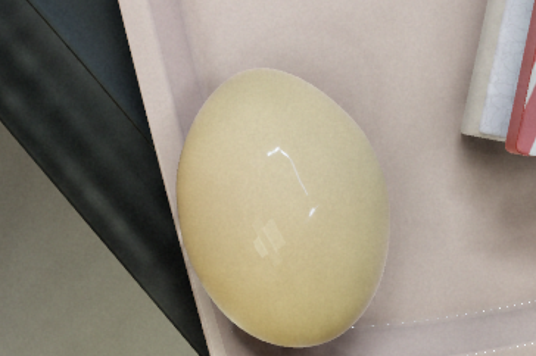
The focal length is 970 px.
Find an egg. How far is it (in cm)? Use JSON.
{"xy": [261, 166], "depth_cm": 17.9}
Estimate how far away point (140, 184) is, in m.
0.226
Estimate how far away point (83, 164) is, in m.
0.226
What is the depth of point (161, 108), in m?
0.210
